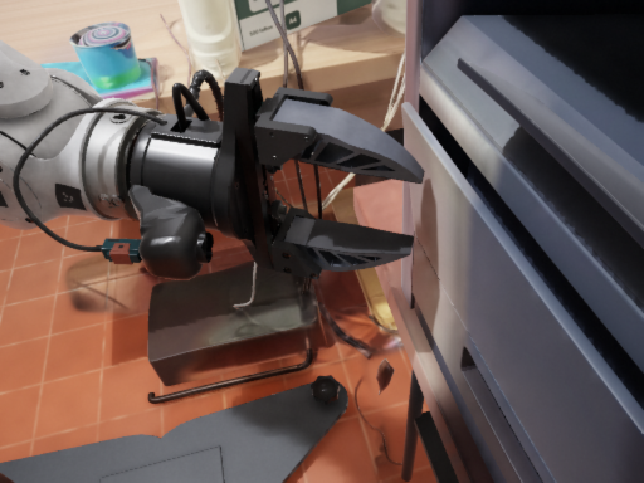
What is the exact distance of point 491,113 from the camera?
233 millimetres

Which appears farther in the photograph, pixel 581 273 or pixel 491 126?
pixel 491 126

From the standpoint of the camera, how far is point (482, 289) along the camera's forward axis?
10.12 inches

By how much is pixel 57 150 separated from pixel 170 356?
3.067ft

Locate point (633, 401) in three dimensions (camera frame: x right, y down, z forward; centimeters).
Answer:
(9.9, 5.1, 16.1)

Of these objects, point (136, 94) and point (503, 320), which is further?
point (136, 94)

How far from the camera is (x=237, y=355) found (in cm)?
124.3

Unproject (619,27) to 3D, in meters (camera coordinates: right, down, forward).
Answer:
(0.163, -0.118, 0.279)

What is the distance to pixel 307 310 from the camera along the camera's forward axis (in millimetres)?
1248

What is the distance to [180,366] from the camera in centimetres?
122.1

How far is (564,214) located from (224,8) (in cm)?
65.7

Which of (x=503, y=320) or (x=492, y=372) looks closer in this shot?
(x=503, y=320)

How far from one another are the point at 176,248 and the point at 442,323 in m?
0.193

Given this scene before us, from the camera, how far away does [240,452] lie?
1100 millimetres

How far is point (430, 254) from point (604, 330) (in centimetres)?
12.4

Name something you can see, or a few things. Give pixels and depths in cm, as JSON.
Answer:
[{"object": "blue cup", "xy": [123, 64], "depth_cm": 72.7}, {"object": "bent dark tube", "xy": [292, 369], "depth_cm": 125.5}, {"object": "whitish cord", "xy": [389, 113], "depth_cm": 81.6}]

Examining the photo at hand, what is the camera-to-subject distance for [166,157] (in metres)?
0.298

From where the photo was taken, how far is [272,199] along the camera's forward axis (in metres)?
0.330
